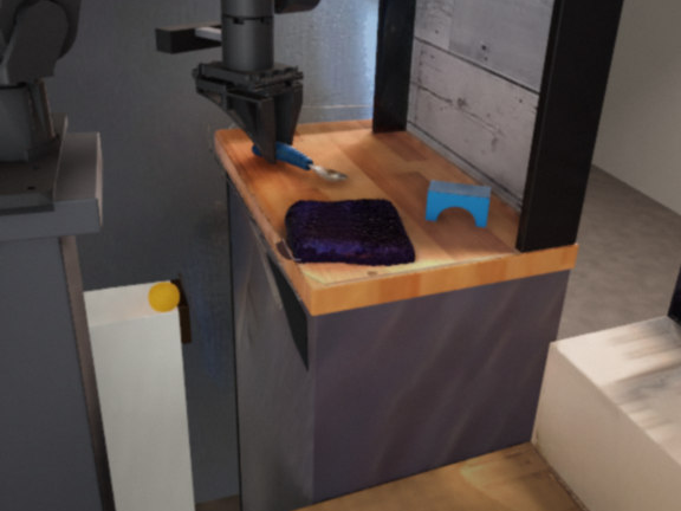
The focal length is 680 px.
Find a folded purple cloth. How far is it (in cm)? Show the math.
Position in the image: (368, 228)
Edge pixels: (287, 232), (406, 232)
Apparent size = 406 - 287 = 119 px
Real size ≈ 10.5 cm
Depth = focal length × real size / apparent size = 680 × 10.5 / 119 = 60.0 cm
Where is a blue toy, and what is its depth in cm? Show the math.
Position in the image: (441, 193)
Edge pixels: (427, 199), (488, 207)
Apparent size = √((488 - 427)² + (207 - 199)²) = 62 px
Real size ≈ 5.8 cm
Depth = focal length × real size / apparent size = 680 × 5.8 / 62 = 63.6 cm
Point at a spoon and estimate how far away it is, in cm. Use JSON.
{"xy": [291, 157], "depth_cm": 75.3}
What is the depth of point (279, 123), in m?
0.777
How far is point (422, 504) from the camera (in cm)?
63.9
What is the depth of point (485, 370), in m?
0.656
